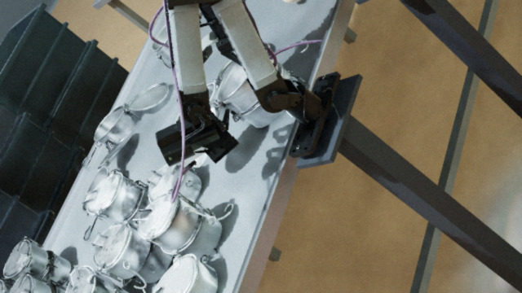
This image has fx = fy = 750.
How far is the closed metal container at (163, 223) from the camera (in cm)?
172.9
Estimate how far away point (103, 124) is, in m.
2.522
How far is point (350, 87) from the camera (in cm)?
156.1
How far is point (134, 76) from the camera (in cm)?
270.9
